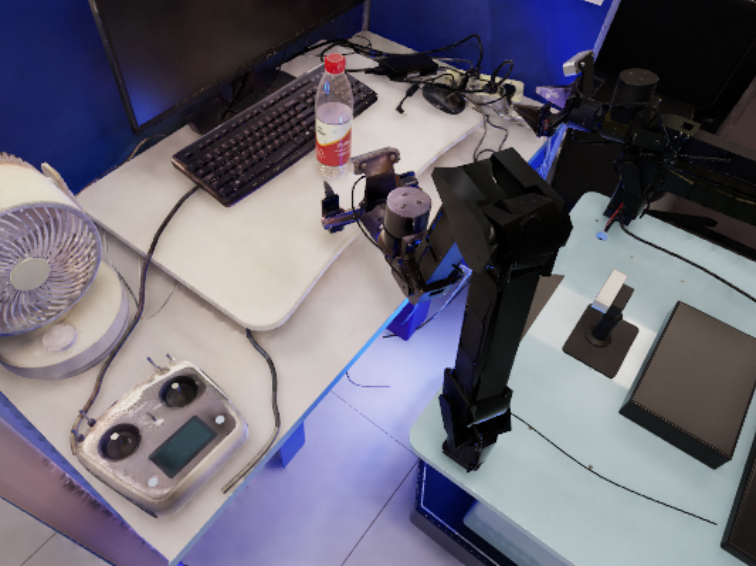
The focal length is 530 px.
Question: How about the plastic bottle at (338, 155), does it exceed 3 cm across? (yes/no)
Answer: yes

